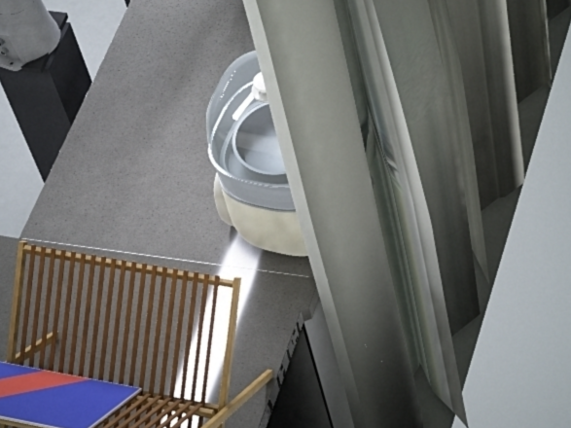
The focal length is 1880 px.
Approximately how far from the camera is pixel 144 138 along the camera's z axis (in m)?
3.912

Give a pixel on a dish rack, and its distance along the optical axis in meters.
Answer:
(175, 405), 3.290 meters

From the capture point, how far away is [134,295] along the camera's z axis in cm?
367.2

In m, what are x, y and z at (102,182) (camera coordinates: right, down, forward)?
(-0.376, -0.065, 3.859)

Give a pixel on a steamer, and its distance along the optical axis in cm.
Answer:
[280,196], 346.9 cm

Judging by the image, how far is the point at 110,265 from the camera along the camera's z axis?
3.357 metres

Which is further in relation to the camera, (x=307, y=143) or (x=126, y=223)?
(x=126, y=223)

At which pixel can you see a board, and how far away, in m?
(87,410), 3.222 m

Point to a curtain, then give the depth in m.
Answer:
[418,275], 3.945 m

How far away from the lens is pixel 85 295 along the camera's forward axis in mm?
3692

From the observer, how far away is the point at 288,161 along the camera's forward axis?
324.1cm

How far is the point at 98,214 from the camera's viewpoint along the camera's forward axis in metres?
3.809

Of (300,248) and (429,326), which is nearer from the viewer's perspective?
(300,248)

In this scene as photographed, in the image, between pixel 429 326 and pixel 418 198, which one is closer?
pixel 418 198

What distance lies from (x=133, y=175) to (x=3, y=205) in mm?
1197

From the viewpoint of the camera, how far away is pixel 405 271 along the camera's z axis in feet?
13.403

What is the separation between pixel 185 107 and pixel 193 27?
0.227m

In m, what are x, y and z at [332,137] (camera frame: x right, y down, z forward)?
(0.083, -0.136, 3.335)

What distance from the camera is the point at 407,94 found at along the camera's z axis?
12.311 feet

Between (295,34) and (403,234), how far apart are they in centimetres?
88.6

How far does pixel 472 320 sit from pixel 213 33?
39.03 inches
